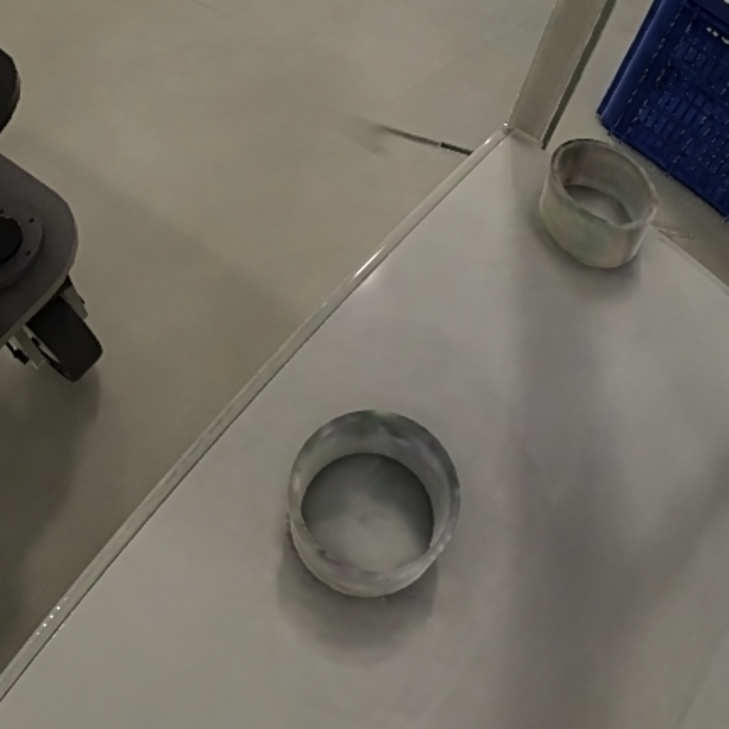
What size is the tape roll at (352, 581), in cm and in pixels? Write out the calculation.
True size ≈ 9.0 cm
Edge pixels: (306, 564), (434, 436)
Size in the image = sqrt((434 - 306)^2 + (564 - 436)^2) = 181 px
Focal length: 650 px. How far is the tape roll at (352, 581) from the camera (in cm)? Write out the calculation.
Distance = focal length * true size / size in the image = 650 * 9.0 / 181 = 32.3 cm
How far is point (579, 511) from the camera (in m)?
0.371
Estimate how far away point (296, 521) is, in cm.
30.6
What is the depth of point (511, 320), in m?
0.405
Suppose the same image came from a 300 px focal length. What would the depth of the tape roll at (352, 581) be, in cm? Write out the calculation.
Distance = focal length * true size / size in the image = 300 * 9.0 / 181 = 14.9 cm
